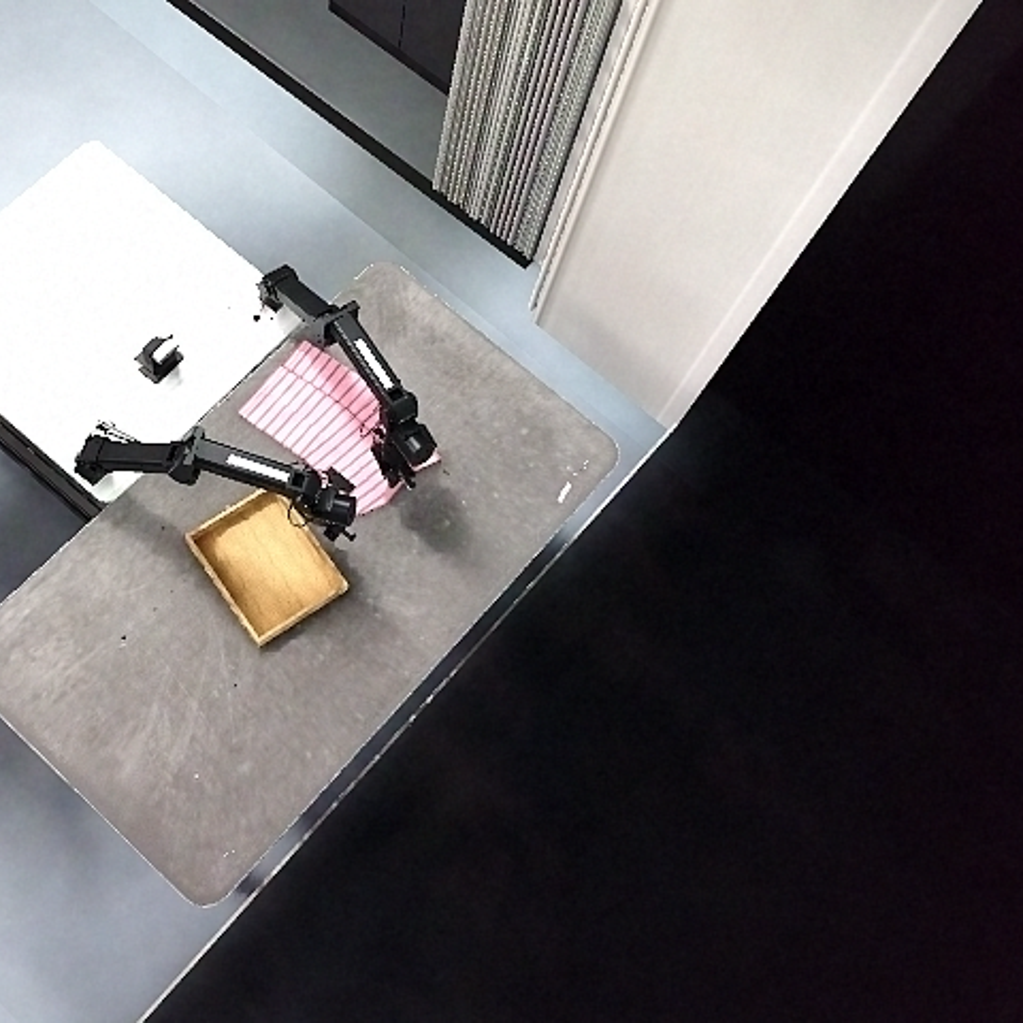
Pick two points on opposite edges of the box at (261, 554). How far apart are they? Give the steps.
Actual size ≈ 30.3 cm
Edge pixels: (228, 505), (304, 617)
Size in pixels = √((304 − 228)² + (617 − 505)²) = 135 px
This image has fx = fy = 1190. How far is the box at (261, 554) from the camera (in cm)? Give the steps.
Depth = focal length × actual size ÷ size in pixels = 1190 × 30.3 ÷ 135 = 267.1 cm
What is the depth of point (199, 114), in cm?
391.7
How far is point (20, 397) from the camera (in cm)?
268.1
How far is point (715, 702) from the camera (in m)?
3.33
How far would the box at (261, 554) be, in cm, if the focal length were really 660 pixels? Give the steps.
Depth = focal length × actual size ÷ size in pixels = 660 × 30.3 ÷ 135 = 148.1 cm
